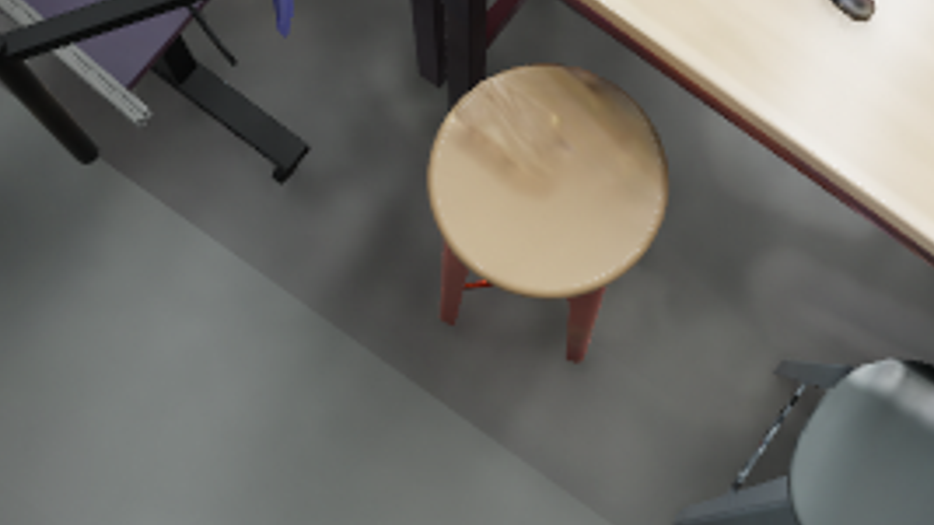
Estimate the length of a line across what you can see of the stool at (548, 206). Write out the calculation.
Real size ≈ 33.0 cm
Edge pixels: (426, 169), (653, 238)
Size in pixels = sqrt((653 - 426)^2 + (238 - 169)^2) = 237 px
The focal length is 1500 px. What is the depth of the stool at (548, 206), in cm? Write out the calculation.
Distance from the camera = focal length * real size / size in pixels = 1500 * 33.0 / 237 = 208.9 cm
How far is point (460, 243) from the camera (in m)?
2.07
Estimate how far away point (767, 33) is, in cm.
182.3
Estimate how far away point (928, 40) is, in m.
1.83
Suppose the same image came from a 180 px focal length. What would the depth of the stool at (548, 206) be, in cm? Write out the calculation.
Distance from the camera = focal length * real size / size in pixels = 180 * 33.0 / 237 = 25.1 cm
